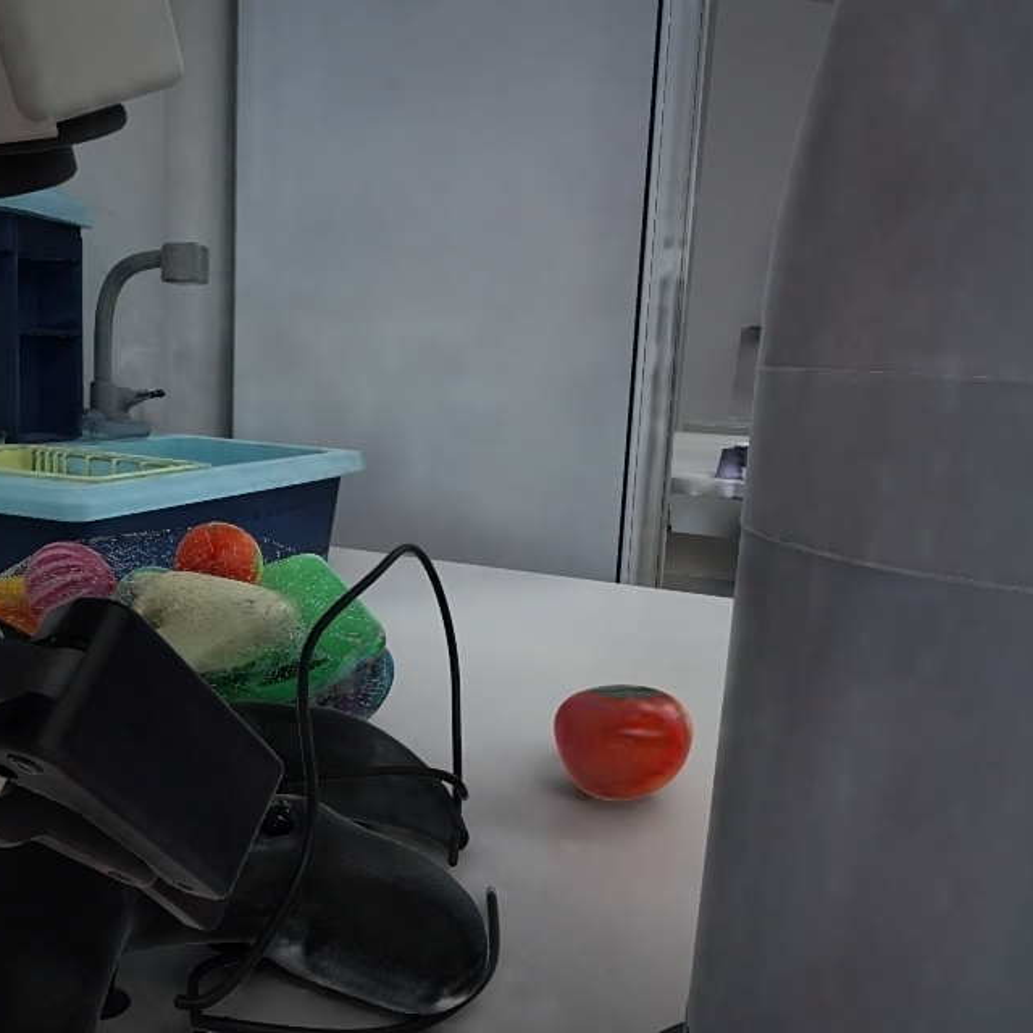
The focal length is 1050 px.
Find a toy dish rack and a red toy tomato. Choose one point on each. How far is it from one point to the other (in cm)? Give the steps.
Toy dish rack: at (25, 460), depth ~ 82.1 cm
Red toy tomato: at (617, 757), depth ~ 45.0 cm
Gap across the image ~ 41.2 cm
Depth gap = 82.1 - 45.0 = 37.1 cm
Straight-line distance = sqrt(gap across the image**2 + depth gap**2) = sqrt(41.2**2 + 37.1**2) = 55.4 cm
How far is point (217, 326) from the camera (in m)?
1.18
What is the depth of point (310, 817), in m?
0.31
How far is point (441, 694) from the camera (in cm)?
60.9
